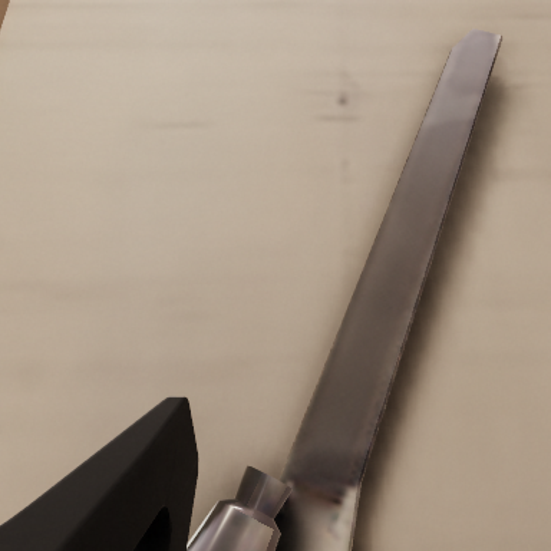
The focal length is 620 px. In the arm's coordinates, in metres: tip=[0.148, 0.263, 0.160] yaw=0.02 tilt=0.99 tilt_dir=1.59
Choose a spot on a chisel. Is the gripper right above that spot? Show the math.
Chisel: pixel (418, 201)
Going straight down, the gripper lands at: (373, 496)
Offset right in the image ≈ 0.016 m
Offset up in the image ≈ 0.091 m
Image right, in the arm's axes = (cos(yaw), sin(yaw)) = (cos(0.02), sin(0.02)) = (1.000, 0.020)
Image up, in the arm's axes = (-sin(yaw), cos(yaw)) = (-0.020, 1.000)
Move = offset right × image right + offset up × image up = 0.016 × (1.000, 0.020) + 0.091 × (-0.020, 1.000) = (0.014, 0.091) m
Goal = tip + move = (0.148, 0.263) + (0.014, 0.091) = (0.162, 0.354) m
Distance to move = √(0.014² + 0.091²) = 0.092 m
Lined up (within 0.02 m)? 0.092 ≥ 0.02, so no
